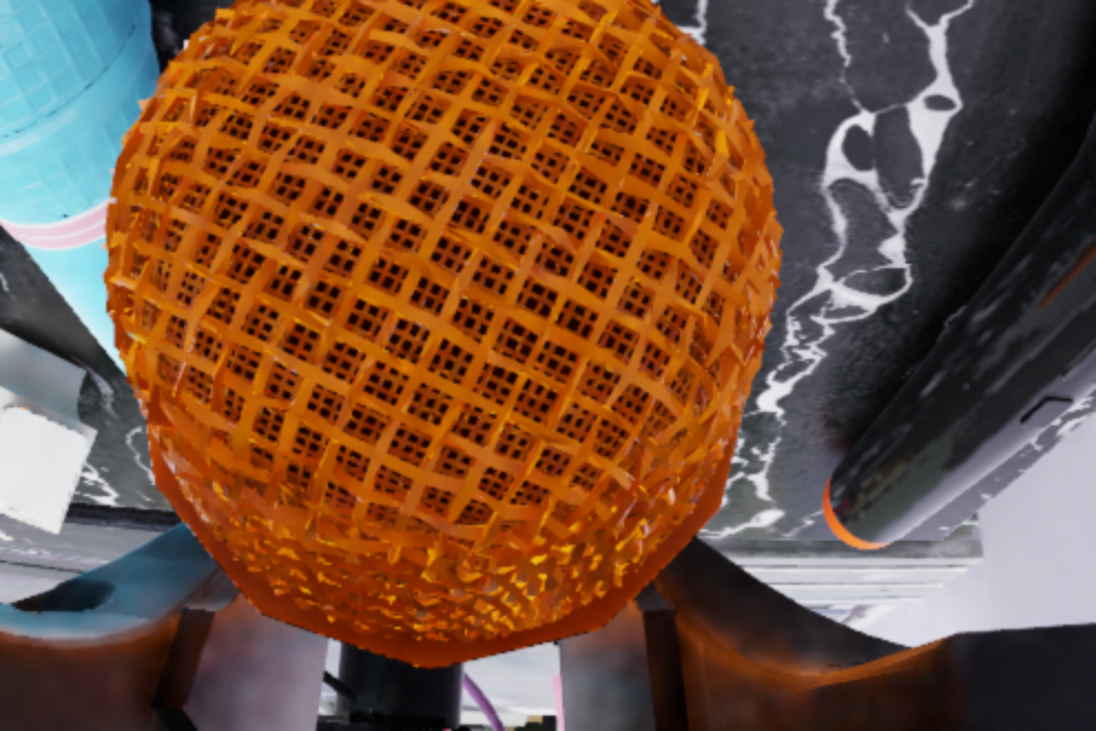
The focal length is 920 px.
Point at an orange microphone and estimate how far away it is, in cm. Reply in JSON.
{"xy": [457, 215], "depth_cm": 4.6}
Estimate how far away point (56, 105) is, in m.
0.117
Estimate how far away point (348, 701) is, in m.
0.411
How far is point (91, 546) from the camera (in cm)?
45.5
